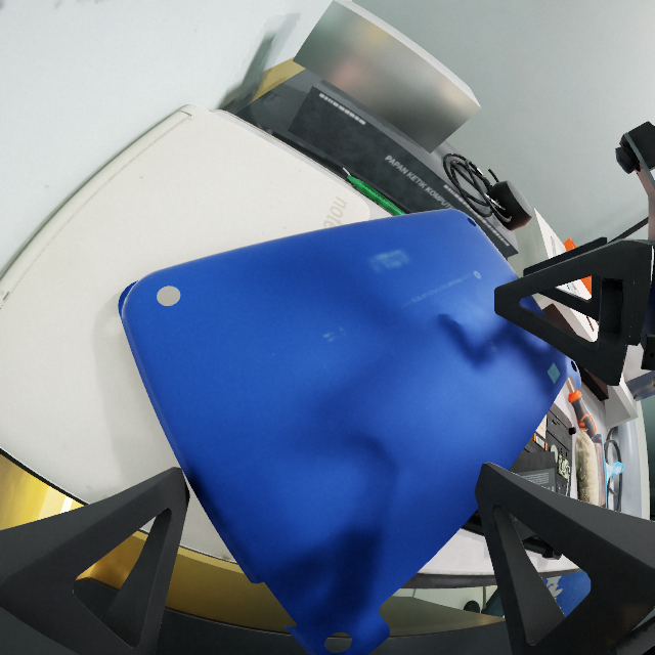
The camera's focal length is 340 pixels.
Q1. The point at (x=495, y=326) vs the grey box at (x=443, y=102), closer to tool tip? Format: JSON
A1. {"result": "point at (x=495, y=326)"}

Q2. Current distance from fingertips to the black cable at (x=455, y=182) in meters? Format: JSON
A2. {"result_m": 0.314}

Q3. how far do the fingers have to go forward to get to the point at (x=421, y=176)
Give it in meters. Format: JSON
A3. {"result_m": 0.256}

